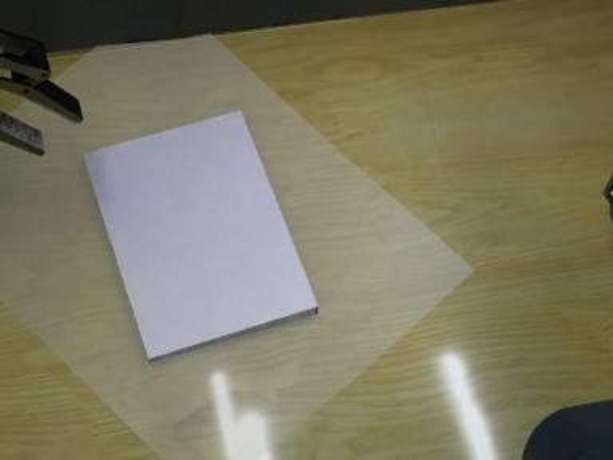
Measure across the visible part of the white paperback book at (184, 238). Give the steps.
Real span ≈ 14.4 cm
Endpoints: (116, 260), (279, 208)
Apparent span = √((279 - 116)² + (260 - 208)²) = 171 px
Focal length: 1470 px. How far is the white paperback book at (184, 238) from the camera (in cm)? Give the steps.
Distance from the camera = focal length × real span / apparent span = 1470 × 14.4 / 171 = 123.8 cm
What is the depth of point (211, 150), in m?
1.29
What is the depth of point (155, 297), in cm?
121.7
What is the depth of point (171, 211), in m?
1.26
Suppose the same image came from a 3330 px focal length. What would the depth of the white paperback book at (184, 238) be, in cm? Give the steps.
Distance from the camera = focal length × real span / apparent span = 3330 × 14.4 / 171 = 280.4 cm
